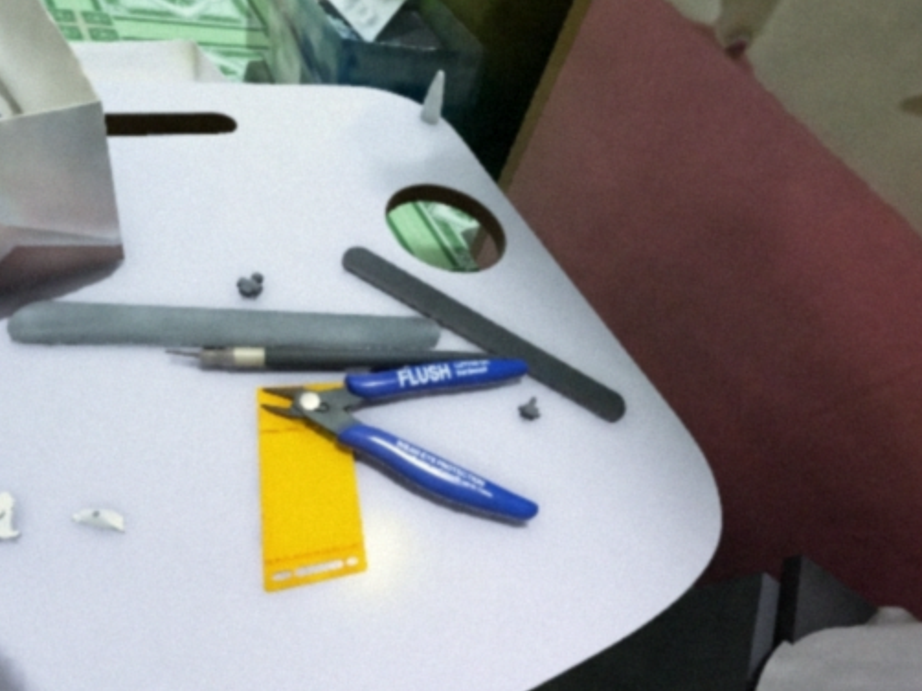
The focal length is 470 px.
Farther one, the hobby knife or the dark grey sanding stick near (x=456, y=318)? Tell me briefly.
The dark grey sanding stick sits farther back.
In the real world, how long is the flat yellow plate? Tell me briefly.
Looks like 65 mm.
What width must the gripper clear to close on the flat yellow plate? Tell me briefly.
36 mm or so.
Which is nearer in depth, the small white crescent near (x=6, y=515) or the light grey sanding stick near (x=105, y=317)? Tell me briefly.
The small white crescent is nearer.
